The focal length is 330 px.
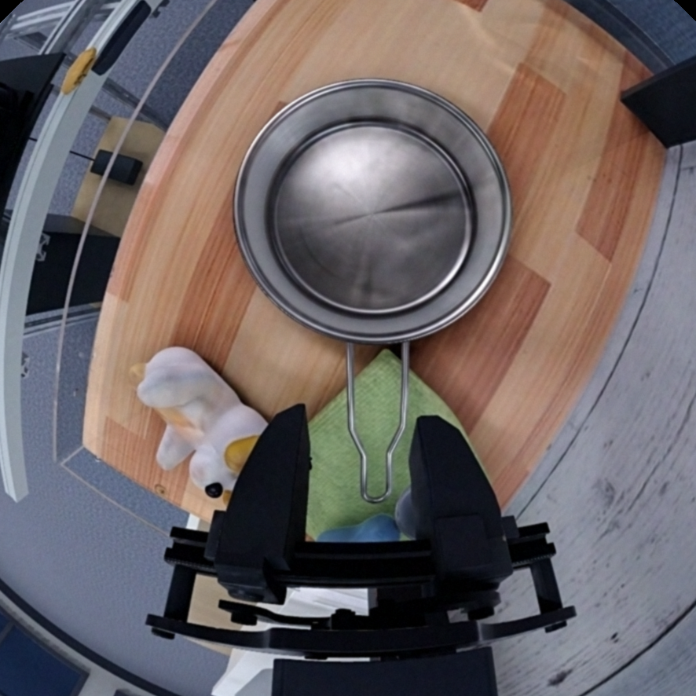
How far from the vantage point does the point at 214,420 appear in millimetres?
121

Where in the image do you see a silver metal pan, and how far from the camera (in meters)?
(422, 206), 0.127 meters

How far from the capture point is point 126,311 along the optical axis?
0.140 metres

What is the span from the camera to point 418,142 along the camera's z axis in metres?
0.121

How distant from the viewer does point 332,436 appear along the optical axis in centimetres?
14.0

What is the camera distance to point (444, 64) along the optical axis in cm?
11.3

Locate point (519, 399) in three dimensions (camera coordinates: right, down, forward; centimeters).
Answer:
(8.3, 2.4, 14.6)

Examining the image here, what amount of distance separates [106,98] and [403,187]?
3.633 feet

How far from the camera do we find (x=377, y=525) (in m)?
0.133

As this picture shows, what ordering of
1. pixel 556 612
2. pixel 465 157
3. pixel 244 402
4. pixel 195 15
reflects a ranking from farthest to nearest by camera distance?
pixel 195 15, pixel 244 402, pixel 465 157, pixel 556 612

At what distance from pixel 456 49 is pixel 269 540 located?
202 millimetres

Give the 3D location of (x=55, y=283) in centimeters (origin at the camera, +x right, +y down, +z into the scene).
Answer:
(-56.2, -13.0, 46.3)

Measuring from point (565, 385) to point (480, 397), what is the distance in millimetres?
49

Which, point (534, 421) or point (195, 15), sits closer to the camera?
point (534, 421)

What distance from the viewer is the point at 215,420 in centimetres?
12.1

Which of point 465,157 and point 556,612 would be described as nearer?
point 556,612

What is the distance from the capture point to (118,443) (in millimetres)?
155

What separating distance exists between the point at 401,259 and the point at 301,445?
0.278 feet
